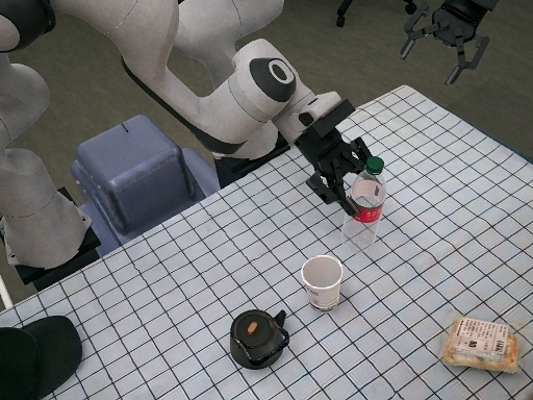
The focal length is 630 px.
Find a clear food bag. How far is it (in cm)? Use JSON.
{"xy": [483, 336], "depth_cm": 103.8}
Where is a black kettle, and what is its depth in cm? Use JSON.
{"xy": [257, 355], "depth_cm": 106.1}
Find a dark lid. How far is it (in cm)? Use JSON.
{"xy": [258, 332], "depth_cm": 107.4}
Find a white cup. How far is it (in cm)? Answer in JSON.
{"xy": [326, 281], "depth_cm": 116.8}
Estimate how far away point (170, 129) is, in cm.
277.3
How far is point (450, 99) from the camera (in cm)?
270.2
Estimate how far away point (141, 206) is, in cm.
149.7
